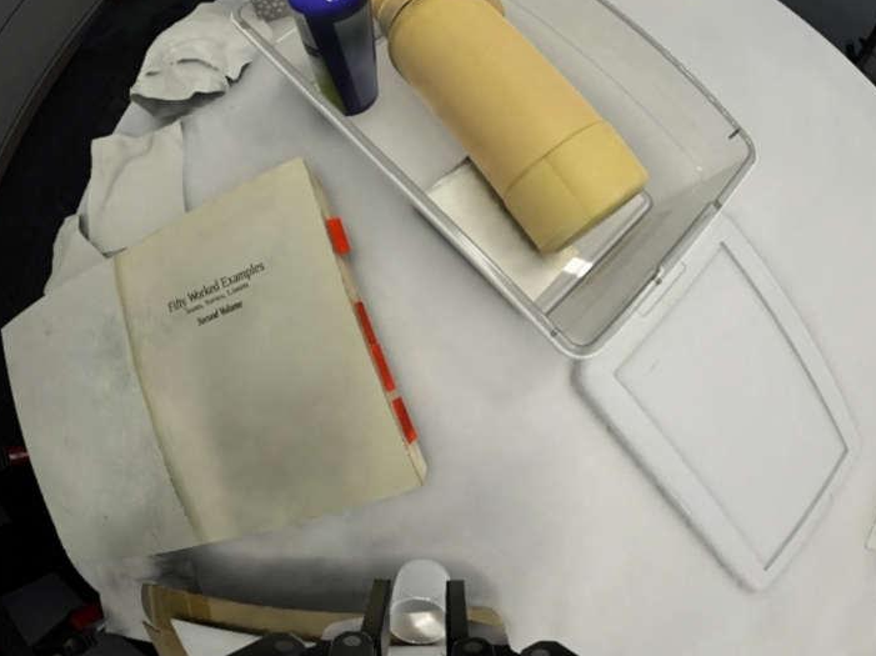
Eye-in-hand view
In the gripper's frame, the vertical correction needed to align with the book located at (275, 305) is 0.126 m up.
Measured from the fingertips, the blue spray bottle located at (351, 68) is 0.309 m away.
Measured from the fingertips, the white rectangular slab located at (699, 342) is 0.285 m away.
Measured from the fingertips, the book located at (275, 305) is 0.203 m away.
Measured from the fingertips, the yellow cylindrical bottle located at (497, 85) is 0.273 m away.
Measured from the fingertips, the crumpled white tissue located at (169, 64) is 0.435 m away.
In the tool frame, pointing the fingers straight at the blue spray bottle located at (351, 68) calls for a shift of 0.055 m left and 0.289 m up.
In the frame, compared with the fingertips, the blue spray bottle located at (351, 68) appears higher.
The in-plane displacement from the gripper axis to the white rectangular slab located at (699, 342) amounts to 0.217 m right and 0.098 m up.
